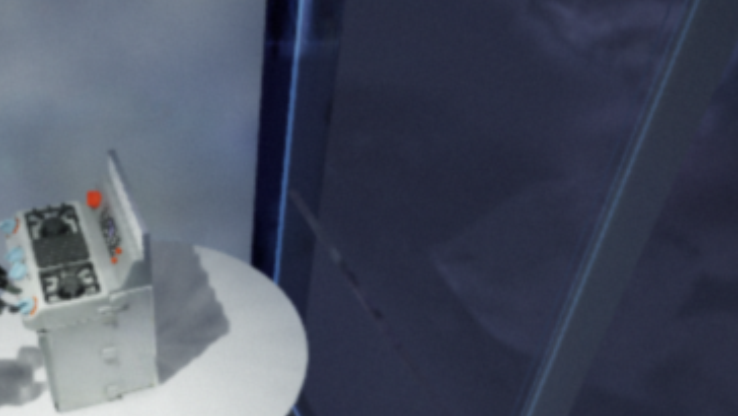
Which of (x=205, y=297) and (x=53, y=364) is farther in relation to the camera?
(x=205, y=297)

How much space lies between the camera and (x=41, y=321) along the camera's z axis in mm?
1760

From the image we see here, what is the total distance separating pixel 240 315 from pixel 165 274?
0.934ft

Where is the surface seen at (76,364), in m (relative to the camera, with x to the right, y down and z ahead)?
(-0.706, 0.375, 1.879)

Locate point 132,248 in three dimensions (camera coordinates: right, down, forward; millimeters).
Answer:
(-547, 94, 1816)

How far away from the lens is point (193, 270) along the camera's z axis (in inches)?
95.97

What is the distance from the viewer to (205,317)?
2287 millimetres

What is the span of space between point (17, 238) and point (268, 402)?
29.72 inches

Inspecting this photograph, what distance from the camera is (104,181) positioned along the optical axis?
6.585 feet

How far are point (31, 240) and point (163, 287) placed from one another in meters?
0.521

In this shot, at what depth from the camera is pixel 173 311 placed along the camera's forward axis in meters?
2.288

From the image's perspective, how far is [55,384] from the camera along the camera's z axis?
188.8 centimetres

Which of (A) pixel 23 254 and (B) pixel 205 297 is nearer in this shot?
(A) pixel 23 254

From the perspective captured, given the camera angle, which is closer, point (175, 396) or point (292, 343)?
point (175, 396)

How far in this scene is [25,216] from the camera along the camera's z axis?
6.520ft

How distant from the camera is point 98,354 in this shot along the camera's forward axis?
1890 millimetres

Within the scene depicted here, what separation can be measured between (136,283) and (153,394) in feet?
1.243

